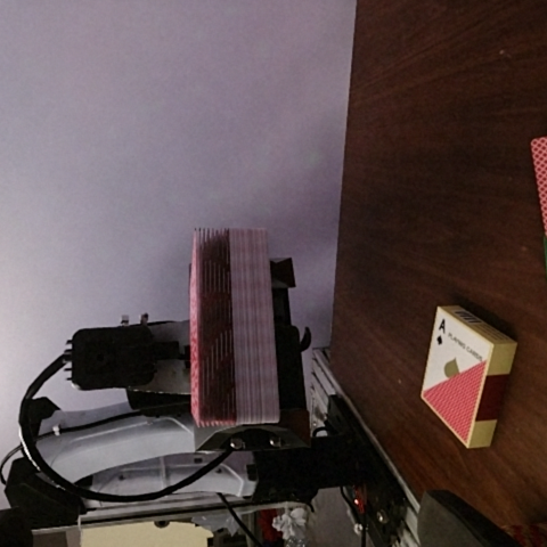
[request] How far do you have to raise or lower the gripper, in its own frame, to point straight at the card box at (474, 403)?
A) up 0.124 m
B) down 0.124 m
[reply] B) down 0.124 m
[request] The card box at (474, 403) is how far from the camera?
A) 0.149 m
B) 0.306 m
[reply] B) 0.306 m
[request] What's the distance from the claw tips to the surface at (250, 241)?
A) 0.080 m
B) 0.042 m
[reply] A) 0.080 m
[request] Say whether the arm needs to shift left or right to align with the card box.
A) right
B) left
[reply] A) right
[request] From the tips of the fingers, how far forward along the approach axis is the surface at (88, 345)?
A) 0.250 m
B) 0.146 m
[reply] B) 0.146 m
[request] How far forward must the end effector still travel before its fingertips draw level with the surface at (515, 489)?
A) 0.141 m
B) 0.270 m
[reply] A) 0.141 m
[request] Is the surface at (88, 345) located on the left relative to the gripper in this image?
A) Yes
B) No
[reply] A) Yes
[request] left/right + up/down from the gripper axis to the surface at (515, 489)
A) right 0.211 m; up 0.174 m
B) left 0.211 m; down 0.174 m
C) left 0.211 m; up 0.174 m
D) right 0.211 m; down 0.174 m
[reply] D) right 0.211 m; down 0.174 m
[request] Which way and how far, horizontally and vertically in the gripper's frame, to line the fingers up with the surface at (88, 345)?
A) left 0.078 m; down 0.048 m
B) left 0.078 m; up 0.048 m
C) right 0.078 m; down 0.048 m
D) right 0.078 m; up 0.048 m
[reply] A) left 0.078 m; down 0.048 m
